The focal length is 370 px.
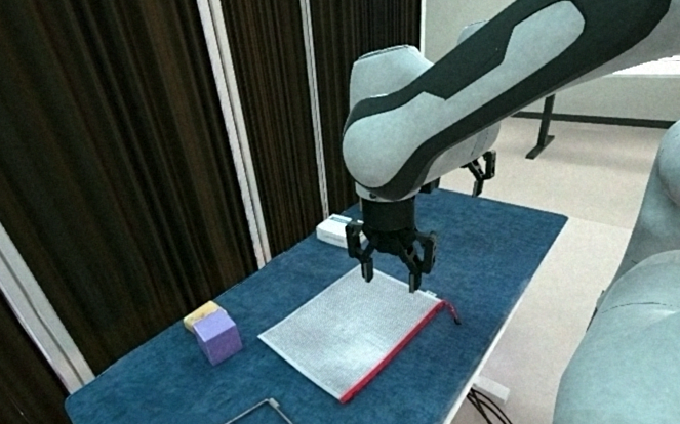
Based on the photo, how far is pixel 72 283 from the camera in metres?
0.761

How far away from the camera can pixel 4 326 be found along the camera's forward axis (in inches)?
26.64

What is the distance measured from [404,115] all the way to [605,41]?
0.430ft

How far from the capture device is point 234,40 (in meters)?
0.885

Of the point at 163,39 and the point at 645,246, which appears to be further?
the point at 163,39

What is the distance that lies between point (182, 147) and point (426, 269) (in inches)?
24.90

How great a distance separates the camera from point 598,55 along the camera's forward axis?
8.64 inches

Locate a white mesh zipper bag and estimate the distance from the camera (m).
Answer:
(344,339), 0.778 m

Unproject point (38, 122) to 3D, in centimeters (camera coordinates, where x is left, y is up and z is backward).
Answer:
(55.9, 16.5, -64.9)

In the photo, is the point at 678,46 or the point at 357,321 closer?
the point at 678,46

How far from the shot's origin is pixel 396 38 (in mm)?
1371

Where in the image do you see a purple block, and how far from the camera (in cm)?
(222,339), 73.5 cm

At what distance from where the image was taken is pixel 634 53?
0.224m

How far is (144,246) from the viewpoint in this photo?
0.851 meters

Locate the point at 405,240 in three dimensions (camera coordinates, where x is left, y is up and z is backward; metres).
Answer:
(-0.091, -0.041, -0.531)

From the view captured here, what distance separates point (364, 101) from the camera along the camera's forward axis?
341mm

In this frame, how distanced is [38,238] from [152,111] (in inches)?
13.56

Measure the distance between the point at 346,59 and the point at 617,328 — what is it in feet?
3.887

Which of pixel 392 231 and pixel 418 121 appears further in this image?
pixel 392 231
